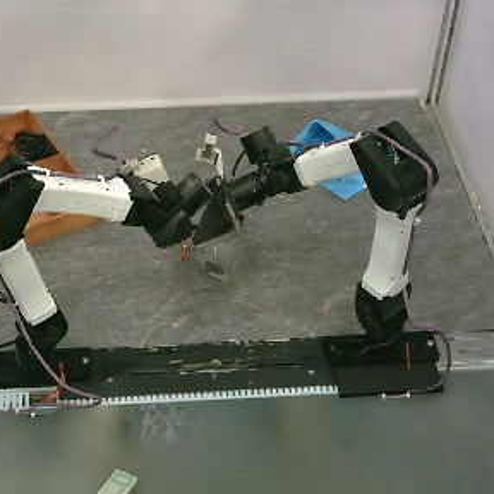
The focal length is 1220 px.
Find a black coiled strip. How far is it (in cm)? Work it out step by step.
Position in the image: (31, 141)
Edge pixels: (15, 150), (48, 139)
Size in the image = sqrt((48 - 15)^2 + (150 - 139)^2) = 35 px
Real size ≈ 7.5 cm
Distance = focal length * real size / size in the image = 1220 * 7.5 / 35 = 261.4 cm
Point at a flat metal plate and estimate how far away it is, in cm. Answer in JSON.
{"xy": [204, 254], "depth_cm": 228.8}
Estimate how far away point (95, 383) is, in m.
2.11
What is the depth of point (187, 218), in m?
2.11
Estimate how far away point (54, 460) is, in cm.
199.2
